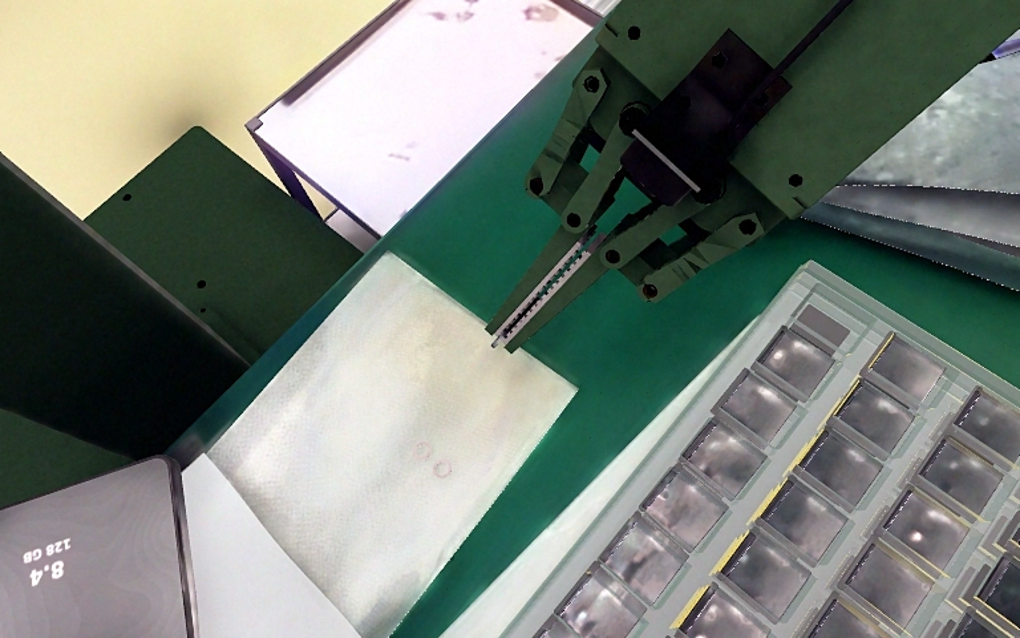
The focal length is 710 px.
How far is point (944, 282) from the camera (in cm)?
37.4
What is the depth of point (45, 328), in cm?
53.7
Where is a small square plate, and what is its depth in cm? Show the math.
Location: (680, 519)
Edge pixels: (656, 488), (709, 530)
Size in pixels = sqrt((709 - 656)^2 + (530 - 488)^2) = 68 px
Real size ≈ 2.7 cm
Distance = focal length * real size / size in pixels = 710 * 2.7 / 68 = 28.2 cm
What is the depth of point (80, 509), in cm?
35.0
